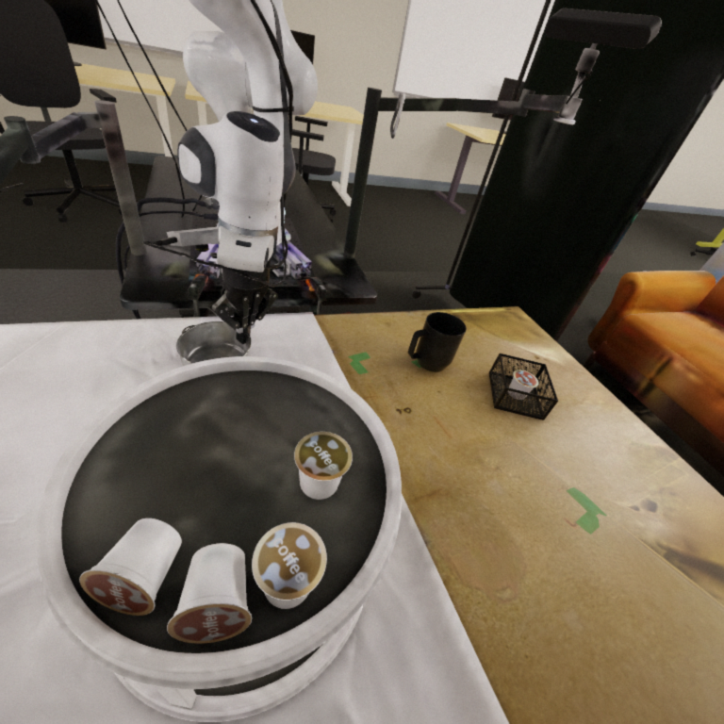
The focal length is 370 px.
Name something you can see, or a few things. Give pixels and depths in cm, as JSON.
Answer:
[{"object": "small white cup", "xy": [328, 456], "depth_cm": 32.5}, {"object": "black mesh box", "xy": [497, 403], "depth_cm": 72.3}, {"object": "black cup", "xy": [433, 343], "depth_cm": 73.5}]

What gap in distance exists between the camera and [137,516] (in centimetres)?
30.4

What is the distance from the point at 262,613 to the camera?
0.269 m

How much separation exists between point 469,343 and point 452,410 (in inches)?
9.63

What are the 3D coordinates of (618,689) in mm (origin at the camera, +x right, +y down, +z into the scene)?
(288, 367, 417)

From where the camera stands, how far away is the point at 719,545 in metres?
0.582

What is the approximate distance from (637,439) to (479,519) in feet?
1.393

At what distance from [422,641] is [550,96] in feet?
3.074

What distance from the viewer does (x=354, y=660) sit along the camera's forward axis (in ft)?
1.299

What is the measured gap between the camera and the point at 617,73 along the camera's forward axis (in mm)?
1448

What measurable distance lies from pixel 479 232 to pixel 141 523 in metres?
2.261

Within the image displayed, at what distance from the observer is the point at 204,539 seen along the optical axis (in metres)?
0.299

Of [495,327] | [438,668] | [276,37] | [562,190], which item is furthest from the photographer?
[562,190]

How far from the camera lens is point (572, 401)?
0.792 meters

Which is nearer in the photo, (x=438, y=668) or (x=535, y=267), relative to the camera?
(x=438, y=668)

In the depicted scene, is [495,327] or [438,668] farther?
[495,327]

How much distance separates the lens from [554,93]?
1670mm

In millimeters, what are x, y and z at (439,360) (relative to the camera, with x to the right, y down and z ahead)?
(158, -3, 754)
